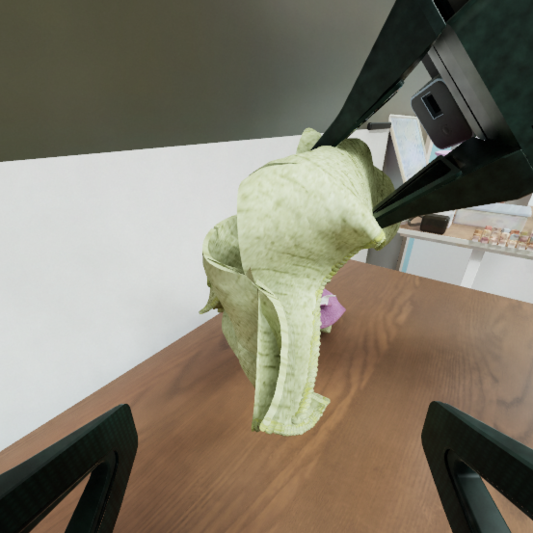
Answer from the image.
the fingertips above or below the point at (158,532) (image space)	above
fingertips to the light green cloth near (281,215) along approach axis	5.4 centimetres
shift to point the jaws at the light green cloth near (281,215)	right by 0.2 centimetres; up by 5.2 centimetres
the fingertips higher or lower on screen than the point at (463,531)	higher
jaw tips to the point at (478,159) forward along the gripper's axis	7.7 centimetres
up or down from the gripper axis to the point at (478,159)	up
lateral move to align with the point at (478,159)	right by 8.6 centimetres
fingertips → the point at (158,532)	33.9 centimetres
